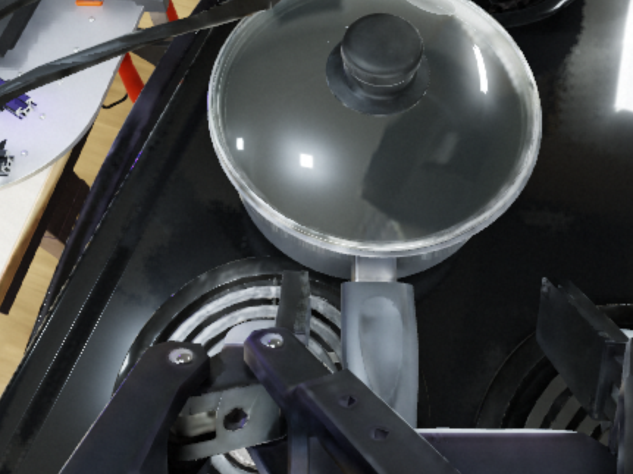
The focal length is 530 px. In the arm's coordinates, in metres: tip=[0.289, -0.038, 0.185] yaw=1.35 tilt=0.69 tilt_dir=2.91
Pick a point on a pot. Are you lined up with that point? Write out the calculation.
Pot: pixel (385, 316)
Spot straight below the gripper: (382, 340)
Offset right in the picture ≈ 0.001 m
Offset up in the picture ≈ 0.012 m
Picture right, in the arm's axes = (cos(yaw), sin(yaw)) = (cos(1.35), sin(1.35)) = (0.219, 0.976)
Picture up, in the arm's axes = (-sin(yaw), cos(yaw)) = (-0.976, 0.219)
Move = offset right · picture right + offset up · picture up = 0.001 · (0.219, 0.976) + 0.012 · (-0.976, 0.219) = (-0.011, 0.004) m
Target = tip + move = (0.289, -0.038) + (-0.011, 0.004) = (0.278, -0.034) m
Distance to move = √((-0.011)² + 0.004²) = 0.012 m
Lined up (within 0.02 m)? 0.012 < 0.02, so yes
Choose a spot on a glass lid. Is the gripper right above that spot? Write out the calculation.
Glass lid: pixel (359, 72)
Spot straight below the gripper: (382, 340)
Offset right in the picture ≈ -0.014 m
Offset up in the picture ≈ 0.121 m
Picture right, in the arm's axes = (cos(yaw), sin(yaw)) = (cos(1.35), sin(1.35)) = (0.219, 0.976)
Picture up, in the arm's axes = (-sin(yaw), cos(yaw)) = (-0.976, 0.219)
Move = offset right · picture right + offset up · picture up = -0.014 · (0.219, 0.976) + 0.121 · (-0.976, 0.219) = (-0.121, 0.013) m
Target = tip + move = (0.289, -0.038) + (-0.121, 0.013) = (0.168, -0.025) m
Distance to move = √((-0.121)² + 0.013²) = 0.122 m
Lined up (within 0.02 m)? 0.122 ≥ 0.02, so no
